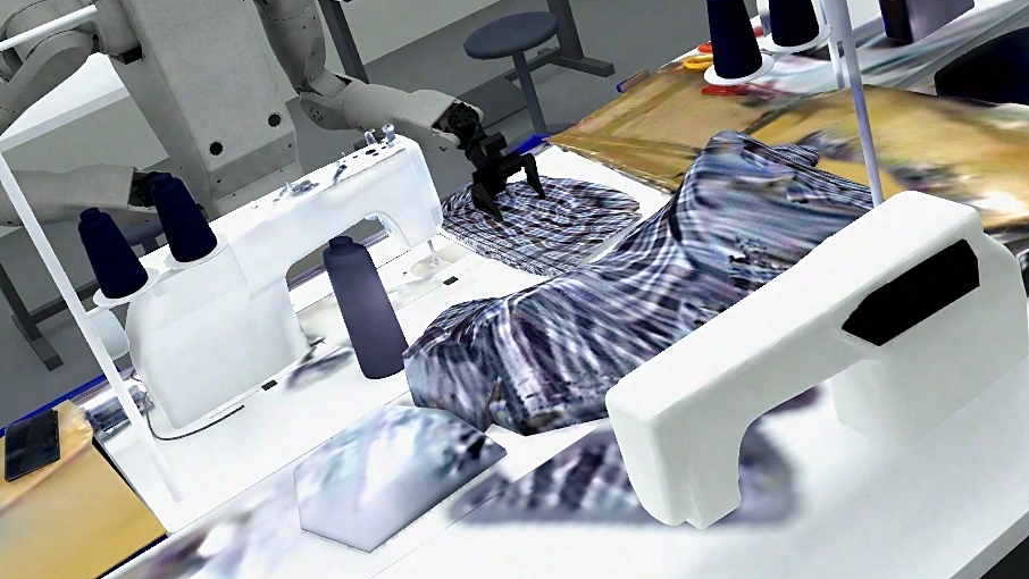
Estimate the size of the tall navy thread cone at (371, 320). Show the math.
Physical size ≈ 23.5 cm
Endpoints: (342, 236), (390, 375)
Size in pixels = √((390 − 342)² + (375 − 236)²) = 147 px
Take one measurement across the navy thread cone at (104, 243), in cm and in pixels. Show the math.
Physical size ≈ 12.6 cm
Endpoints: (87, 209), (130, 294)
Size in pixels = √((130 − 87)² + (294 − 209)²) = 95 px
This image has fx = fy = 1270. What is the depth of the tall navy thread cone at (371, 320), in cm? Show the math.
Depth = focal length × physical size / size in pixels = 1270 × 23.5 / 147 = 203.0 cm
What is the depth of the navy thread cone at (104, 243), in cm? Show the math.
Depth = focal length × physical size / size in pixels = 1270 × 12.6 / 95 = 168.4 cm
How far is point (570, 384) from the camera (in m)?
1.776
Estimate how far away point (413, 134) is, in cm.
249.9
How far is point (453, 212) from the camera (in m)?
2.440
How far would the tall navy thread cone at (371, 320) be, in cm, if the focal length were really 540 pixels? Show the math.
Depth = focal length × physical size / size in pixels = 540 × 23.5 / 147 = 86.3 cm
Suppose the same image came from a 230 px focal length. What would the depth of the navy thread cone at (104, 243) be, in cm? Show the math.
Depth = focal length × physical size / size in pixels = 230 × 12.6 / 95 = 30.5 cm
